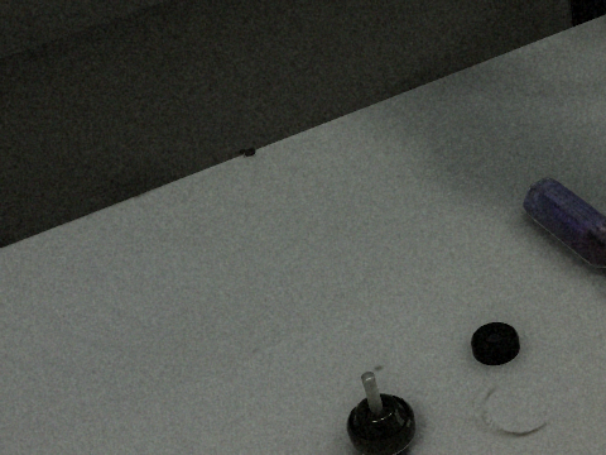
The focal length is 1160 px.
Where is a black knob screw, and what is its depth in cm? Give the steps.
Pixel: (394, 431)
Endpoints: (353, 447), (397, 395)
Span in pixels = √((397 − 353)² + (447 − 395)²) = 68 px
Real span ≈ 2.7 cm
Distance from the camera = focal length × real span / span in pixels = 1160 × 2.7 / 68 = 46.1 cm
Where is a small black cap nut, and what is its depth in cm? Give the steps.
Pixel: (489, 345)
Endpoints: (471, 343), (519, 343)
Span in pixels = 519 − 471 = 48 px
Real span ≈ 2.0 cm
Distance from the camera = focal length × real span / span in pixels = 1160 × 2.0 / 48 = 48.3 cm
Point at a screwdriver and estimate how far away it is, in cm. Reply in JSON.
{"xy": [583, 224], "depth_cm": 51.5}
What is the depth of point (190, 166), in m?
2.214
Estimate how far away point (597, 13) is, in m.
1.318
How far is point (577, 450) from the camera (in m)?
0.439
